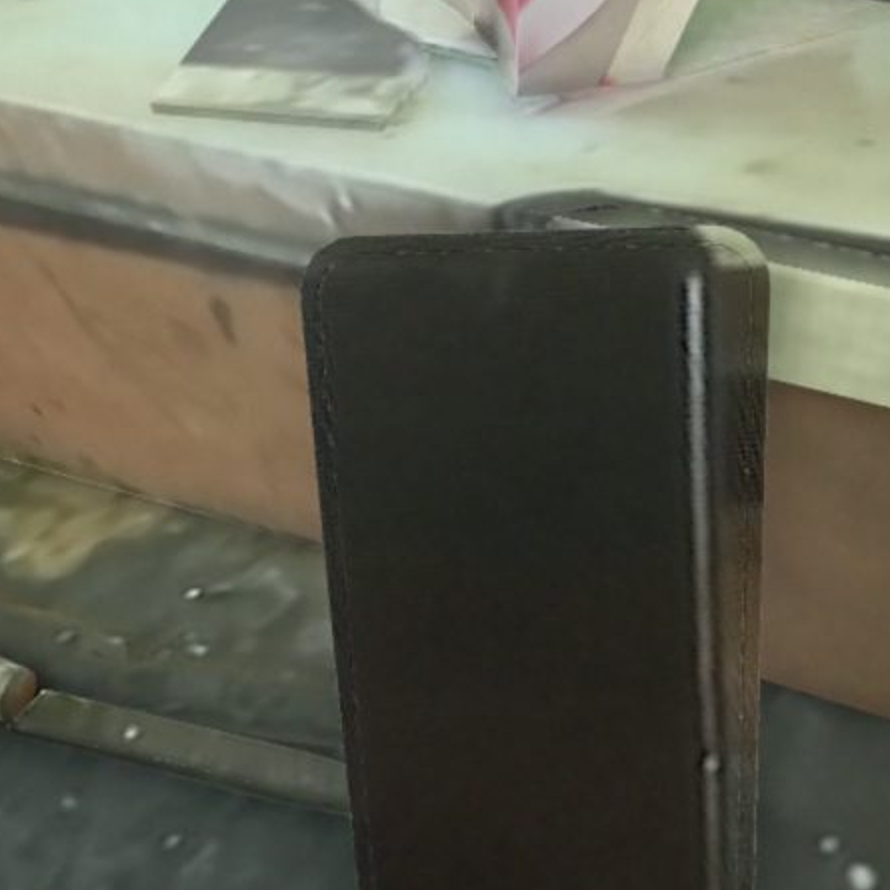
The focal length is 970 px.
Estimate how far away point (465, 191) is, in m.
0.180
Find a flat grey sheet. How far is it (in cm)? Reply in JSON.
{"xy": [291, 31], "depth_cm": 21.5}
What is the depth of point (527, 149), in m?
0.190
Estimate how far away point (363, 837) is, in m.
0.181
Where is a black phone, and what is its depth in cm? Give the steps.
Location: (483, 441)
Edge pixels: (336, 681), (760, 681)
Size in the image = 760 - 336 = 424 px
Real size ≈ 7.6 cm
Distance = focal length · real size / size in the image = 970 · 7.6 / 424 = 17.4 cm
